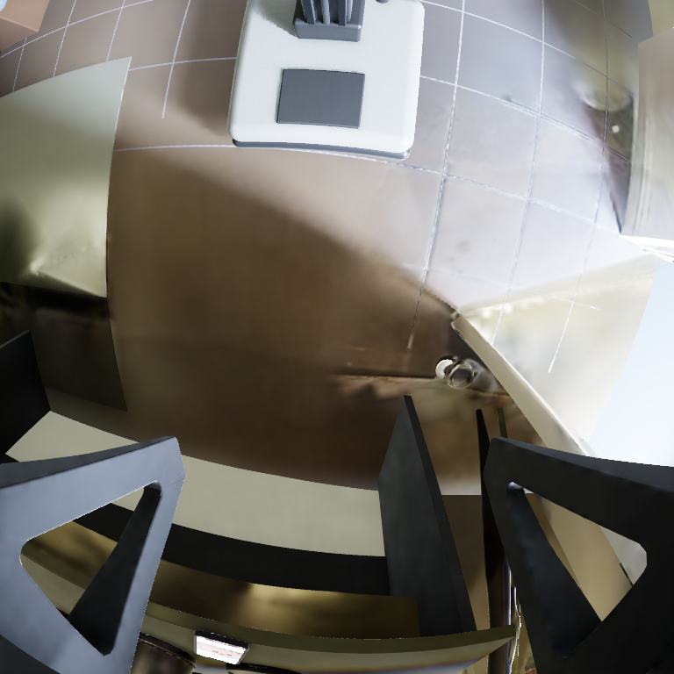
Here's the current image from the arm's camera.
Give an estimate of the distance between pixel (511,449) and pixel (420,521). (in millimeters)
It comes to 853 millimeters.
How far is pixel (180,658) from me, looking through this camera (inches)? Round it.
About 14 inches from the camera.
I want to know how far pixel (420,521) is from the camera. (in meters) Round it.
Around 0.78 meters.
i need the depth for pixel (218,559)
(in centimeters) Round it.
Its depth is about 88 centimeters.
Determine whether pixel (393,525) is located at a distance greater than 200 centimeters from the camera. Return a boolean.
false
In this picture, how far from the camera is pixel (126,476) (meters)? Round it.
Pixel (126,476) sits about 0.06 meters away.
